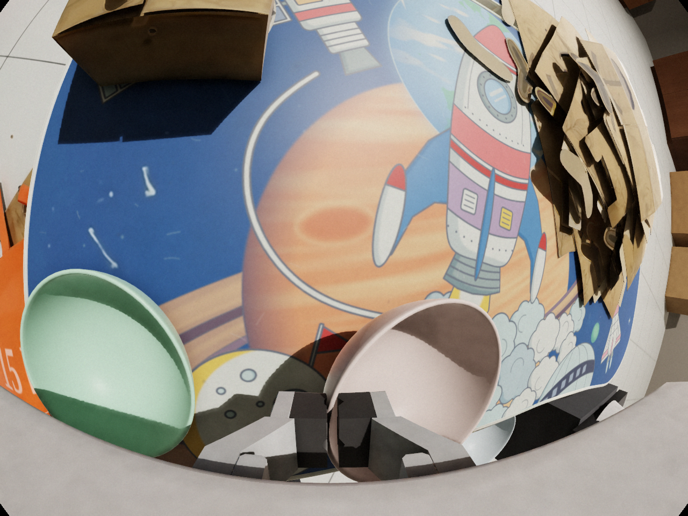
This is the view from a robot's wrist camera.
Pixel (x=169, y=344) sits 9.6cm from the camera.
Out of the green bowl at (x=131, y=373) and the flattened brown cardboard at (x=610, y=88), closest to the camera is the green bowl.
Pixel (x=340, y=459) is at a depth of 6.6cm.
